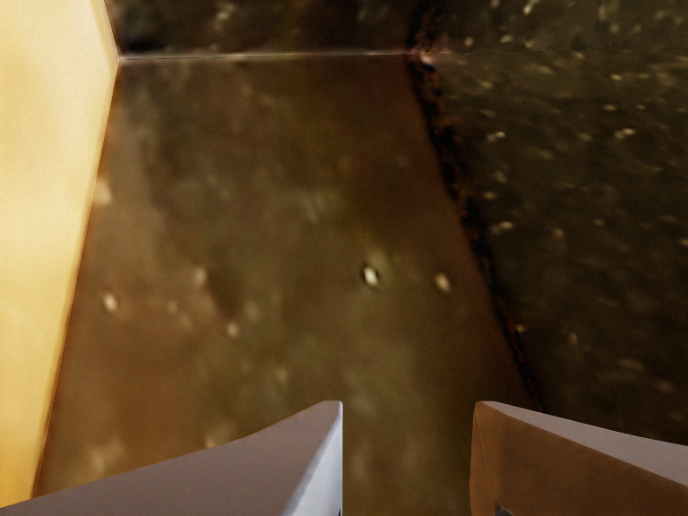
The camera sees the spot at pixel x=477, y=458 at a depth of 9 cm.
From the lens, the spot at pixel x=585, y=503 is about 5 cm away.
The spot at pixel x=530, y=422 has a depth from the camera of 7 cm.
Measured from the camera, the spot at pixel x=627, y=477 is 5 cm away.
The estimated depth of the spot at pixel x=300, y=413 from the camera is 8 cm.
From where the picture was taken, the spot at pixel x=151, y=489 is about 4 cm away.
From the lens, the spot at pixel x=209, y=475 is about 4 cm away.
